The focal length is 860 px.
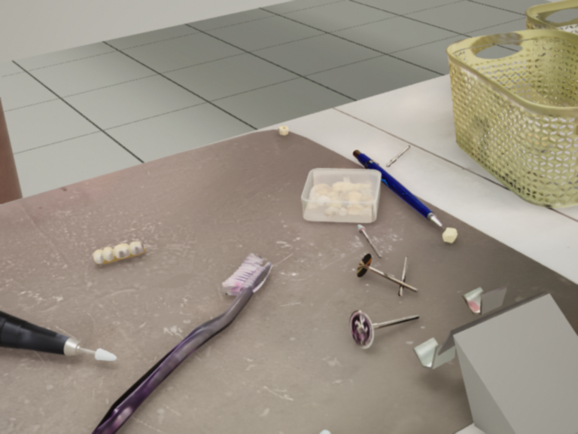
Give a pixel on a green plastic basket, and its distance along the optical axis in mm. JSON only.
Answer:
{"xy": [514, 173], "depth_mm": 639}

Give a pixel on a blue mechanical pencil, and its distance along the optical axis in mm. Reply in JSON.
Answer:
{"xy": [418, 203], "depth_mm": 625}

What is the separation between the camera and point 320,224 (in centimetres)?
62.4

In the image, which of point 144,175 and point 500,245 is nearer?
point 500,245

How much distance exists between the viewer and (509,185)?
65.1cm

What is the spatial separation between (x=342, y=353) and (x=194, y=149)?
32.1cm

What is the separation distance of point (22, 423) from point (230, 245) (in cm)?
20.3

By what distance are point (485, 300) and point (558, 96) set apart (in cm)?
34.5

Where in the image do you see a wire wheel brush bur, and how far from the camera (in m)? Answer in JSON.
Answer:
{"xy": [363, 271], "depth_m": 0.555}

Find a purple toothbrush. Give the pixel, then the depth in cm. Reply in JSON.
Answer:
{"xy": [171, 360], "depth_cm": 47.5}

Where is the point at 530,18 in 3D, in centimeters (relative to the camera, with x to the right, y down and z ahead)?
(21.9, -17.9, 77.5)

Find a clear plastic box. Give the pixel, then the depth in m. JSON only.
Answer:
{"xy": [321, 211], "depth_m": 0.620}

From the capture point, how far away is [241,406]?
0.452 metres

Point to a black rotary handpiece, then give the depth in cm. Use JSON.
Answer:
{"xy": [10, 328], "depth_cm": 49.5}

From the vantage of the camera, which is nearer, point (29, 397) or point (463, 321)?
point (29, 397)

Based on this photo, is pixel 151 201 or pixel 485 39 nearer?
pixel 151 201

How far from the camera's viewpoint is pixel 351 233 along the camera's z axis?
609mm

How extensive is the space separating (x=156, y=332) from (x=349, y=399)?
13.1 centimetres

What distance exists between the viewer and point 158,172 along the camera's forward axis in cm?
71.8

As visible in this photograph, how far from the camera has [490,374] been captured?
1.371 feet

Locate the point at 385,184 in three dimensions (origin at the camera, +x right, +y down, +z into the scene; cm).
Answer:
(7.5, -2.5, 66.6)

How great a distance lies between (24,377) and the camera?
483mm

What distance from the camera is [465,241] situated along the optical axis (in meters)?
0.592
